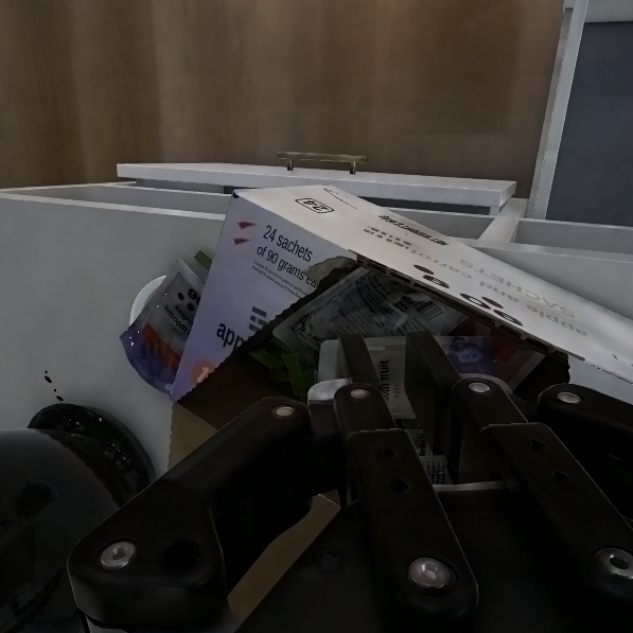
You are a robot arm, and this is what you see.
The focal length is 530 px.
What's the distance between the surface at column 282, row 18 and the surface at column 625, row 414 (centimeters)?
Somewhere around 101.4 cm.
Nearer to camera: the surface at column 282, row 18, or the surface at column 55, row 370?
Pretty sure it's the surface at column 55, row 370.
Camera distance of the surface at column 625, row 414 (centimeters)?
Roughly 11.3 cm.
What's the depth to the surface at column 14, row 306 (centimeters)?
55.5 cm, roughly.
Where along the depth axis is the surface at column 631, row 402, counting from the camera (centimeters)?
Around 22.3 cm.
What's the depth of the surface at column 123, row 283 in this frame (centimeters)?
49.0 cm, roughly.
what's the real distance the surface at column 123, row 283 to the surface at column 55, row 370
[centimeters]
Roughly 15.0 cm in a straight line.
